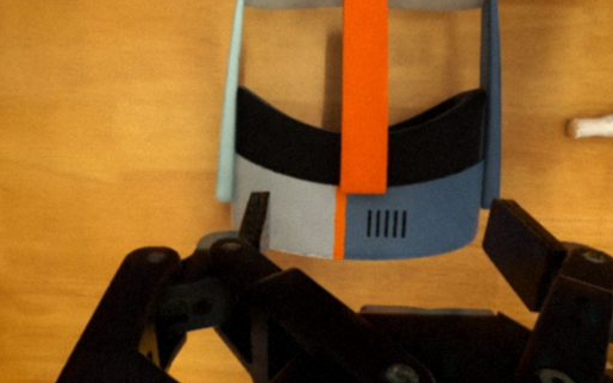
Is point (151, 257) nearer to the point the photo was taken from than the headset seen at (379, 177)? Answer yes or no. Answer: Yes.
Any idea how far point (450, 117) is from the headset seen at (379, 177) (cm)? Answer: 5.6
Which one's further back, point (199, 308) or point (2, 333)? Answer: point (2, 333)
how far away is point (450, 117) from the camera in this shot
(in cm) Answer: 25.0
